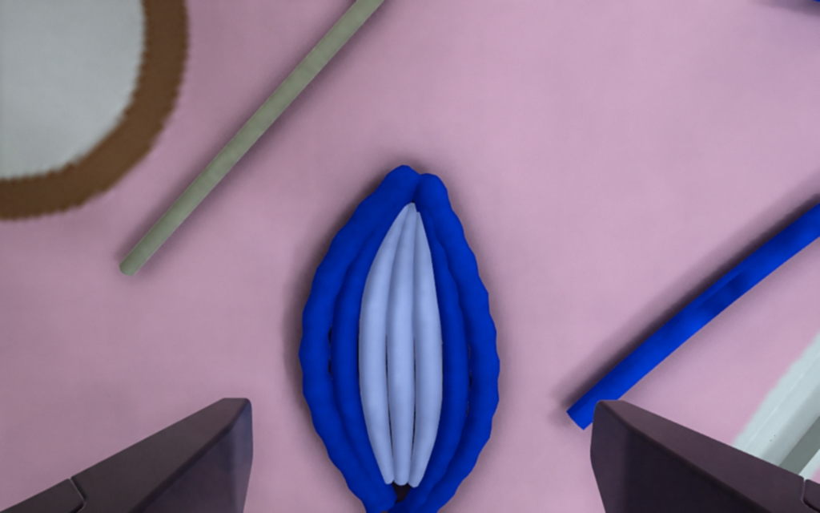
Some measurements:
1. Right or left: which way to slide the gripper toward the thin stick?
Left.
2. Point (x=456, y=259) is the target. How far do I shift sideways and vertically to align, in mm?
8 mm to the right and 19 mm up.
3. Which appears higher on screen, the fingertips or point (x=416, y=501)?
The fingertips.
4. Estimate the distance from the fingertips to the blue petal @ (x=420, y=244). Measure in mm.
39 mm.
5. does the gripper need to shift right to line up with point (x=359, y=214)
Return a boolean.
False
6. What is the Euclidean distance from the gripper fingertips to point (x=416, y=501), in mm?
45 mm.
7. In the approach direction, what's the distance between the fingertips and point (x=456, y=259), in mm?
31 mm.
